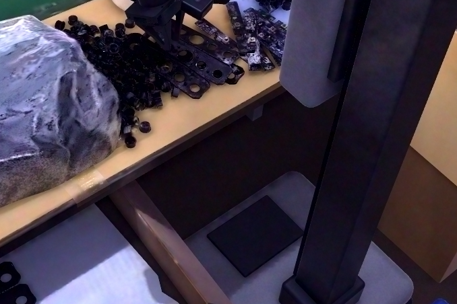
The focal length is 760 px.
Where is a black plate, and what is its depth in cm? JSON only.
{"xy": [195, 79], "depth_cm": 145.1}
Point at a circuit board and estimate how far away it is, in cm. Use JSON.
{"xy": [254, 40], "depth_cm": 152.5}
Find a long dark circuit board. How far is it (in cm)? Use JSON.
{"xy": [242, 46], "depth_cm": 152.5}
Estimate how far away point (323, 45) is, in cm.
118.1
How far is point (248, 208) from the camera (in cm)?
192.7
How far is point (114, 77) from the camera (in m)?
1.413
